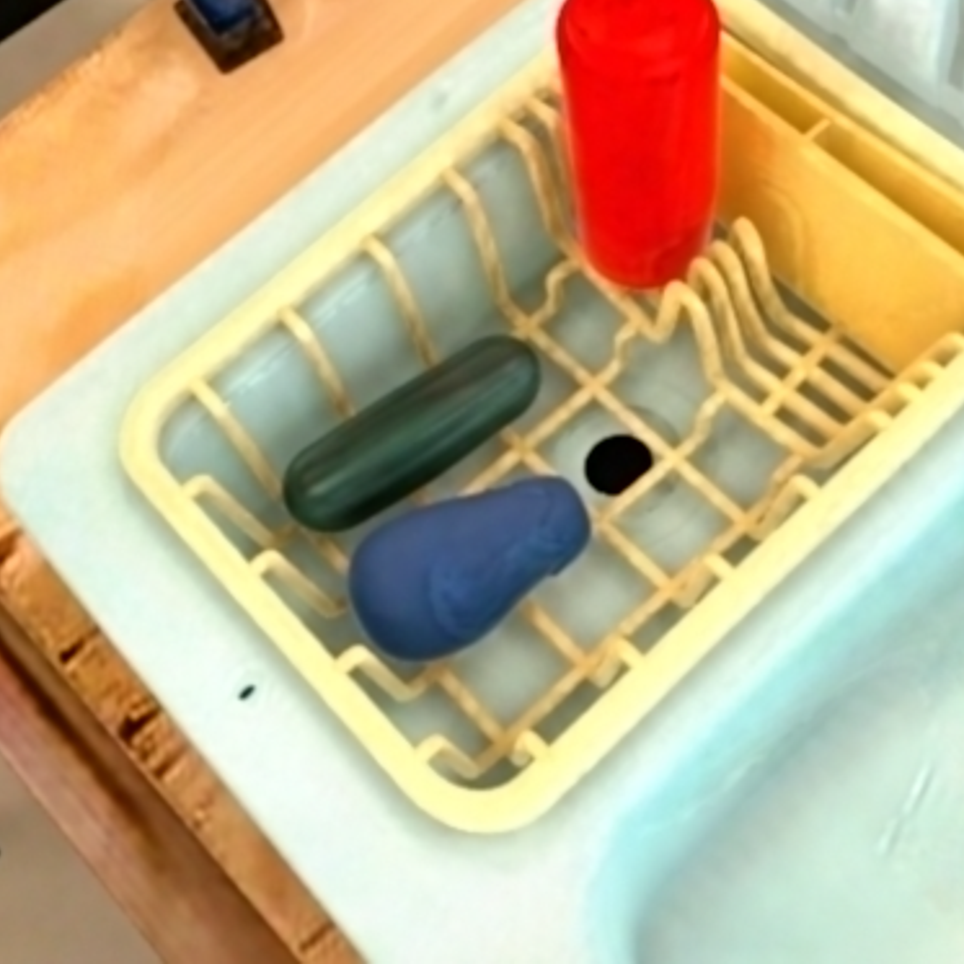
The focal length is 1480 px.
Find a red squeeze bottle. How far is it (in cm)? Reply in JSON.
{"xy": [626, 104], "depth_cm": 29.8}
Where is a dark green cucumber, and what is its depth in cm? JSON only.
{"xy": [440, 430], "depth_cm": 35.2}
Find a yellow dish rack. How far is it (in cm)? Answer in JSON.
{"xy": [908, 226], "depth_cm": 32.5}
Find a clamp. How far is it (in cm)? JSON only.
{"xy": [220, 9], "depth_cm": 47.3}
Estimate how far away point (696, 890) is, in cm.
32.6
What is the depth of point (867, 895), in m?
0.32
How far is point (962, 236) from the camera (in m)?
0.33
